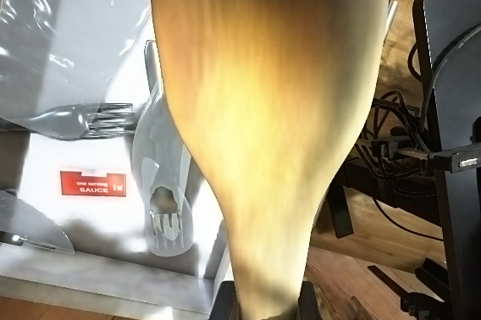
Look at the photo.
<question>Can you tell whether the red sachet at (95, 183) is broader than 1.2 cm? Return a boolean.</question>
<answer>true</answer>
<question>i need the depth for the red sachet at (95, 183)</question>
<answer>9.0 in</answer>
